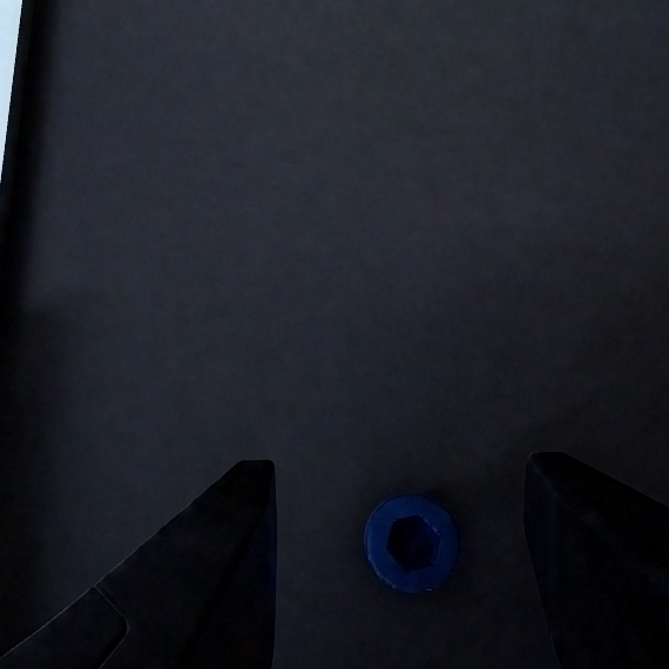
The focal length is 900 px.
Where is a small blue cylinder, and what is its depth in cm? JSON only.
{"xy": [400, 547], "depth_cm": 12.5}
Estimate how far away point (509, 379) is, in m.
0.15
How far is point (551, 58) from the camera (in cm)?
17.1
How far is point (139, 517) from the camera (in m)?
0.15
